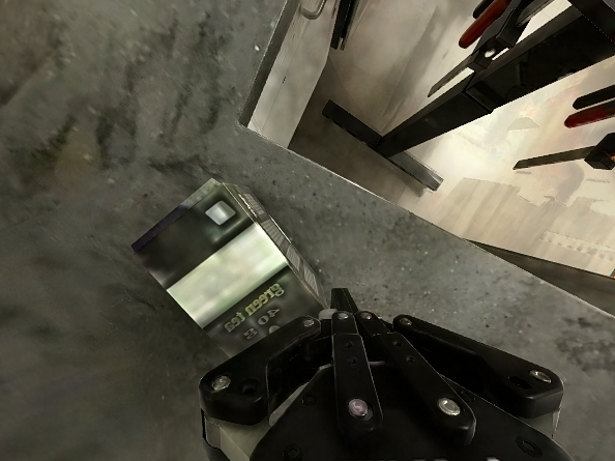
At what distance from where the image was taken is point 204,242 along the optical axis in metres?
0.169

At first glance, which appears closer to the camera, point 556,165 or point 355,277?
point 355,277

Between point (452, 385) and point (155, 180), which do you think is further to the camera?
point (155, 180)

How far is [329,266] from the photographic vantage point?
26.5 centimetres

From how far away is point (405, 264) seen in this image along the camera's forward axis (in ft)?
0.883

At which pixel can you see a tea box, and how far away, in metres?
[231,228], 0.169 metres

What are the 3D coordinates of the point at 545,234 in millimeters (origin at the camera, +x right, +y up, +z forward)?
(1210, -24, 1196)

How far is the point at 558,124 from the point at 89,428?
71.91 inches

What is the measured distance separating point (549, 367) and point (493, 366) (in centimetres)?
34.9

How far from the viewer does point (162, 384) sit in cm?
27.7

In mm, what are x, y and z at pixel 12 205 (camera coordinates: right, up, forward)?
(-302, 25, 239)

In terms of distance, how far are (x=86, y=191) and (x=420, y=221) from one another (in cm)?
35.6

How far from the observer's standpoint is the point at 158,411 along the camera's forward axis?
0.283 m

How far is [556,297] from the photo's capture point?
28.5 centimetres

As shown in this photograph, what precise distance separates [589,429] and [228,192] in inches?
21.98

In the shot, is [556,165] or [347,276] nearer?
[347,276]

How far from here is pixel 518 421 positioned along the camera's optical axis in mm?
67

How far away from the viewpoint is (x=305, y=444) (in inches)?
2.35
